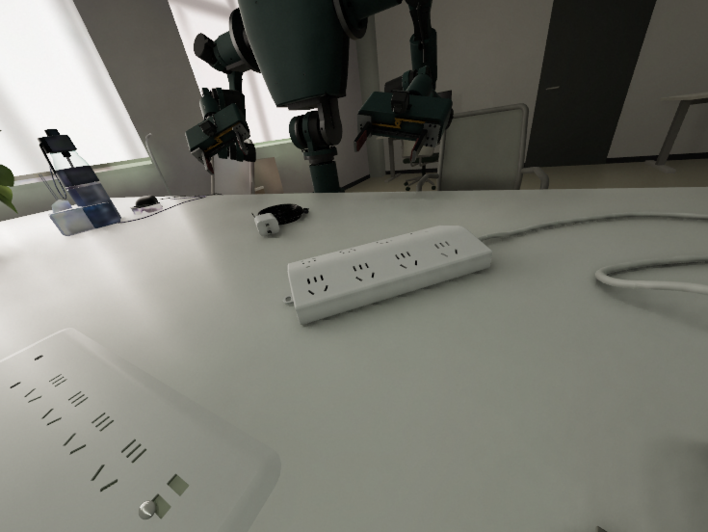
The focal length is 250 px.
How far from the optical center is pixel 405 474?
0.394 feet

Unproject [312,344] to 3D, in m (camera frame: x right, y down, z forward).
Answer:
(-0.033, 0.063, 0.204)

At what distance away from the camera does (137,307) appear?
0.965 ft

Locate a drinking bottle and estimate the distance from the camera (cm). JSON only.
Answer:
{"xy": [73, 177], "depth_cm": 68.3}

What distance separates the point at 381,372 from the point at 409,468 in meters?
0.057

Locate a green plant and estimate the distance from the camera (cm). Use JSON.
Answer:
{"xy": [5, 173], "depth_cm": 58.9}

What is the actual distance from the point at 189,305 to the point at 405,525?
278 millimetres

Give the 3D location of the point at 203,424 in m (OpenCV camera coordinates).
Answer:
(-0.092, 0.097, 0.155)

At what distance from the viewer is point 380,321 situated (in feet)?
0.711

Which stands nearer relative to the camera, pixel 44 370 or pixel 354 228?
pixel 44 370

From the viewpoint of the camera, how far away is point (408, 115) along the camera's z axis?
0.422 metres

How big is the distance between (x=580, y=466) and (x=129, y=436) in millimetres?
244

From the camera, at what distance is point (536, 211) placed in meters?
0.385

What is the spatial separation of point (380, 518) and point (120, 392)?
19.8 cm

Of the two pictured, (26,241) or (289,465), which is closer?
(289,465)

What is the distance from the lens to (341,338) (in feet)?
0.672

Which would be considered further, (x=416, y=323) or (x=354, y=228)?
(x=354, y=228)

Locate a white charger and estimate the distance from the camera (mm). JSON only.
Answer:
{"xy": [277, 216], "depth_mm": 498}

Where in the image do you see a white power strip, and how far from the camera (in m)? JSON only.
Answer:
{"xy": [404, 265], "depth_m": 0.245}

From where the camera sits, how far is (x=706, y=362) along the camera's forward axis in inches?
5.76

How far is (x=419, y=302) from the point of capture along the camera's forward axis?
23.2cm
